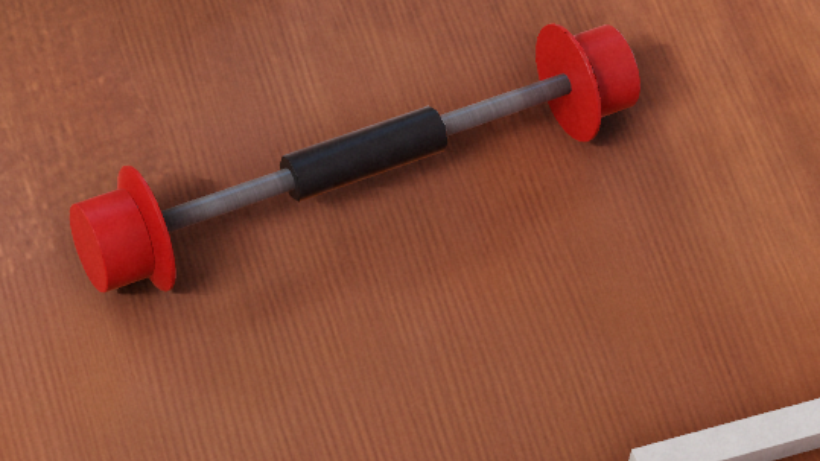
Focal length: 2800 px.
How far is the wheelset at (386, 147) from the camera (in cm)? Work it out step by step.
True size ≈ 16.1 cm
Edges: (77, 251), (637, 64)
Apparent size = √((637 - 77)² + (251 - 64)²) = 590 px
Distance from the camera = focal length × true size / apparent size = 2800 × 16.1 / 590 = 76.4 cm
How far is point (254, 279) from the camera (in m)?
0.737
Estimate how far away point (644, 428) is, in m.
0.725
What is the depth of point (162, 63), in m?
0.778
